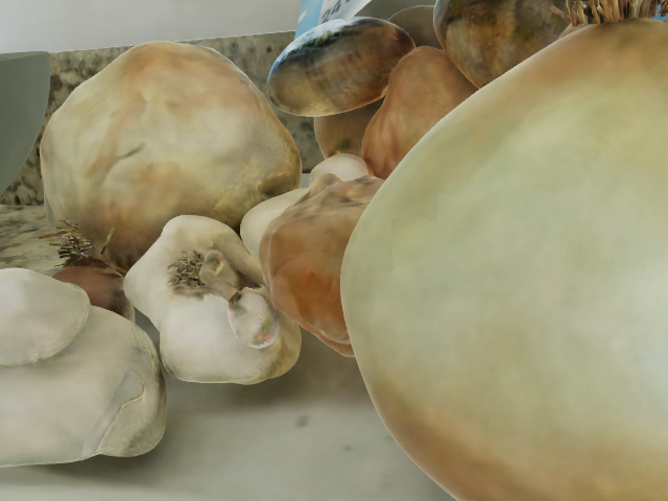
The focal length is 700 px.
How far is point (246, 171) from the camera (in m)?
0.238
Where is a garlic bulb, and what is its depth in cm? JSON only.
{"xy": [227, 325], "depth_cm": 19.5}
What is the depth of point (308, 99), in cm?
27.7
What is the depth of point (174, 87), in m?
0.229
